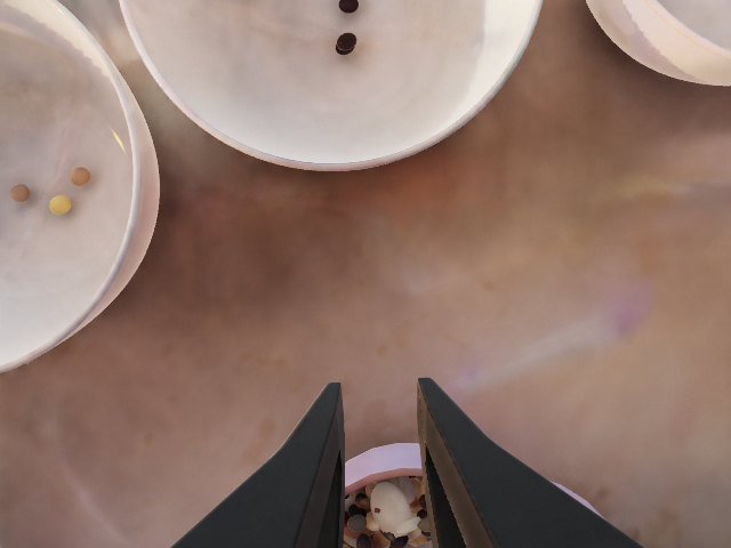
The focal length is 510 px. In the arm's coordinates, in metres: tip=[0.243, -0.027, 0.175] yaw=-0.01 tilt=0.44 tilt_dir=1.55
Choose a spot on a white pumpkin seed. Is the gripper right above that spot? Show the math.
White pumpkin seed: pixel (392, 498)
Going straight down, the gripper lands at: (374, 340)
Error right in the picture ≈ 0.002 m
Error up in the picture ≈ -0.050 m
Picture right, in the arm's axes = (cos(yaw), sin(yaw)) = (cos(-0.01), sin(-0.01)) = (1.000, -0.010)
Picture up, in the arm's axes = (-sin(yaw), cos(yaw)) = (0.010, 1.000)
Move = error right · picture right + error up · picture up = 0.002 · (1.000, -0.010) + (-0.050) · (0.010, 1.000) = (0.002, -0.050) m
Goal = tip + move = (0.243, -0.027) + (0.002, -0.050) = (0.245, -0.077) m
Length of the move = √(0.002² + (-0.050)²) = 0.050 m
Lined up (within 0.02 m)? 0.050 ≥ 0.02, so no
